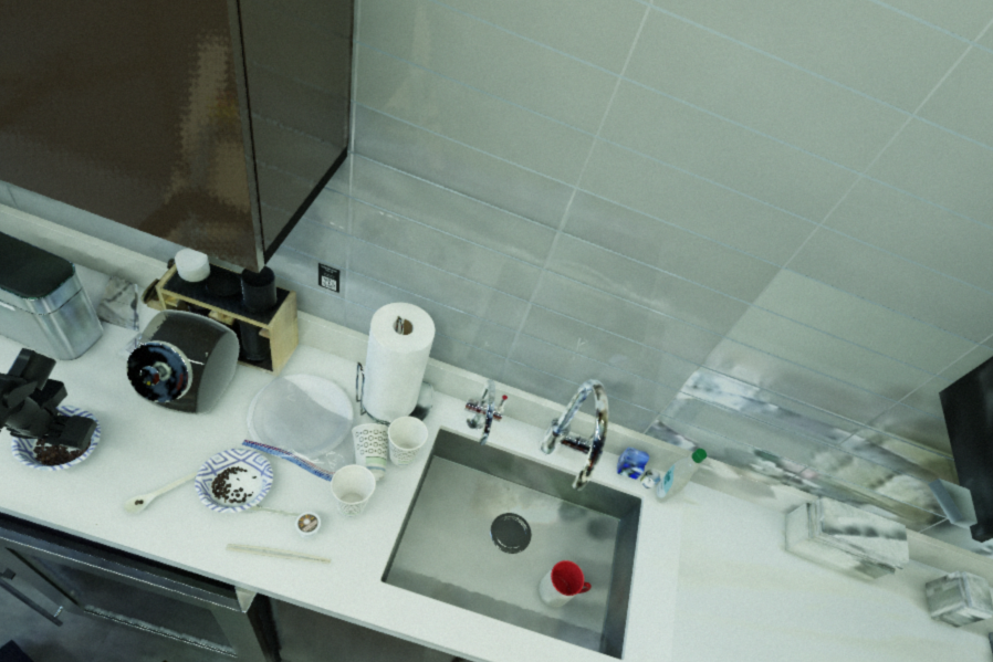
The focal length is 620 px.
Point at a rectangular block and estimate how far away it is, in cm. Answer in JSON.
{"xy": [827, 513], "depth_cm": 156.5}
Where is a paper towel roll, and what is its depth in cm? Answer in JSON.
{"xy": [400, 389], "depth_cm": 138.6}
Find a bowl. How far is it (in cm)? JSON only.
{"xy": [254, 481], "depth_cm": 136.2}
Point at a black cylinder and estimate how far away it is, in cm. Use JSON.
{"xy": [262, 296], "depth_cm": 134.7}
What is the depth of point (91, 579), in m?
1.38
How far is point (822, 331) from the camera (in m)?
1.21
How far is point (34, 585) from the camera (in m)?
1.55
